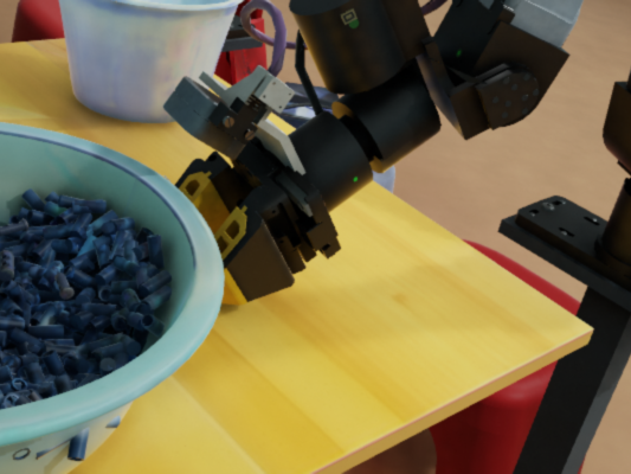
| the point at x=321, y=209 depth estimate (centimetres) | 54.6 |
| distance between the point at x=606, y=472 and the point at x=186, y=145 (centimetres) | 82.4 |
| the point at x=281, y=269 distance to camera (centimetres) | 56.5 |
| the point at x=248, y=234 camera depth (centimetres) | 54.0 |
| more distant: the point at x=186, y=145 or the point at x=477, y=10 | point at x=186, y=145 |
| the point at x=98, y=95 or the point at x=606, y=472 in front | point at x=98, y=95 |
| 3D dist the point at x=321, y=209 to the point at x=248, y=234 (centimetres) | 4.6 |
